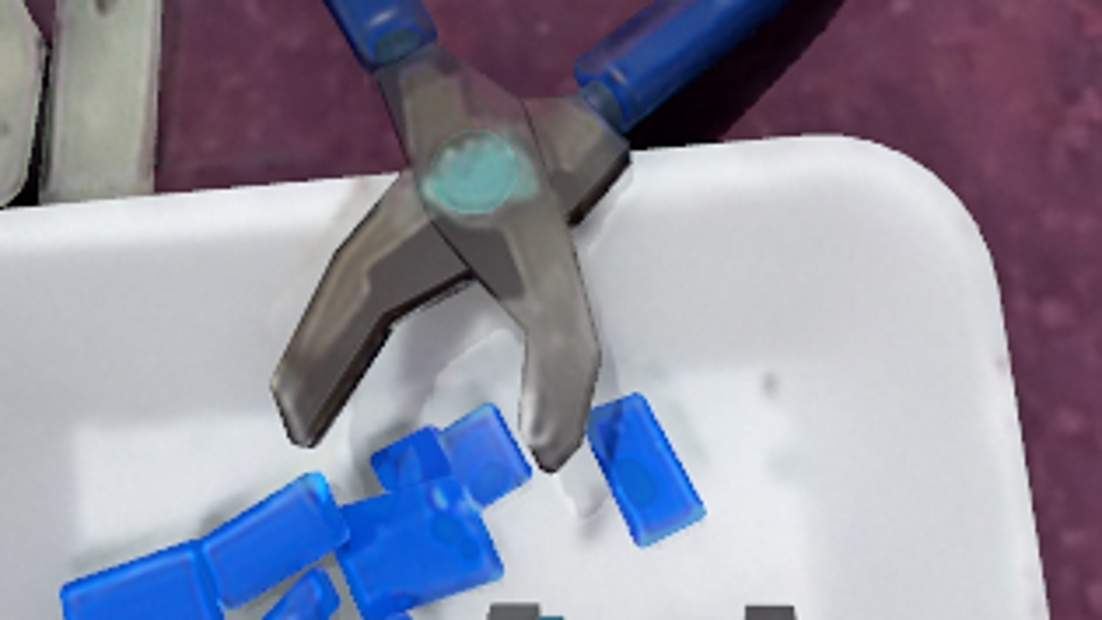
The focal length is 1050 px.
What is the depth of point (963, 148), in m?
0.164
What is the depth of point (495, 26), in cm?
16.8
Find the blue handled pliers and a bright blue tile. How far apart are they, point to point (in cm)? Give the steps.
Blue handled pliers: pixel (446, 236), depth ≈ 13.1 cm
Bright blue tile: pixel (260, 544), depth ≈ 14.4 cm
Gap in the image plane ≈ 5.0 cm
Depth gap = 14.4 - 13.1 = 1.3 cm
Straight-line distance = √(gap in the image plane² + depth gap²) = √(5.0² + 1.3²) = 5.2 cm
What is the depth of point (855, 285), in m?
0.145
